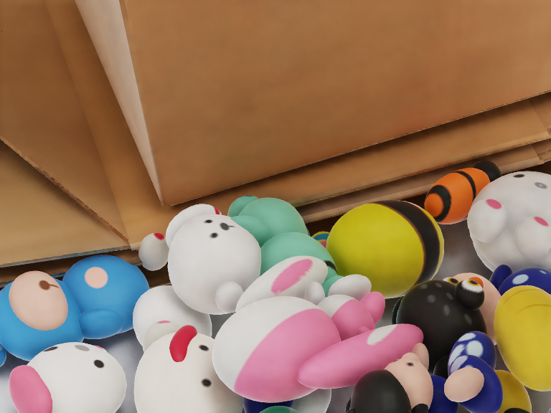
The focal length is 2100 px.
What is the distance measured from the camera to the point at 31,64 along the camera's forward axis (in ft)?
2.534

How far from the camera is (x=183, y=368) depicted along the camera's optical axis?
25.75 inches

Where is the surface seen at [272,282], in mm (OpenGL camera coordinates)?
(-1, -24, -659)

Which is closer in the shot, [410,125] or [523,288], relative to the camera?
[523,288]

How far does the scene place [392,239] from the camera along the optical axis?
0.684 meters

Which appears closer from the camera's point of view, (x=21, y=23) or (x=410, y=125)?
(x=410, y=125)

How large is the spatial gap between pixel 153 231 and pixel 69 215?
0.031 m

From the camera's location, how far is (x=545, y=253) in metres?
0.684

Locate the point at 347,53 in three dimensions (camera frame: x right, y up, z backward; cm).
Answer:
(2.4, 5.1, -69.7)

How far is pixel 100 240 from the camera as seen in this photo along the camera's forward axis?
2.341 ft

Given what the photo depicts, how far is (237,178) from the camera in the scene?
720 millimetres

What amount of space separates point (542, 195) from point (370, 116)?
6.7 cm

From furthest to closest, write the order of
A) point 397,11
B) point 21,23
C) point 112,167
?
point 21,23, point 112,167, point 397,11

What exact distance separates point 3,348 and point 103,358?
0.135 feet

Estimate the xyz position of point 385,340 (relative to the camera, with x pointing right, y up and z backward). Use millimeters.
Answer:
(34, -42, -649)

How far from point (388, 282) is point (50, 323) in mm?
111

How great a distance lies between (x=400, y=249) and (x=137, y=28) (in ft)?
0.368

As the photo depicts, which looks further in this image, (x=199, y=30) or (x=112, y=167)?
(x=112, y=167)

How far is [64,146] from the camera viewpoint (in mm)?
741

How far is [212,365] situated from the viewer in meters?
0.658

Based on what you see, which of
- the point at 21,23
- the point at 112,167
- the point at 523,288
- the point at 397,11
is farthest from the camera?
the point at 21,23

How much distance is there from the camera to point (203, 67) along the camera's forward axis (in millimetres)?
682

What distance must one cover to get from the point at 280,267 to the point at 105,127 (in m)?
0.117
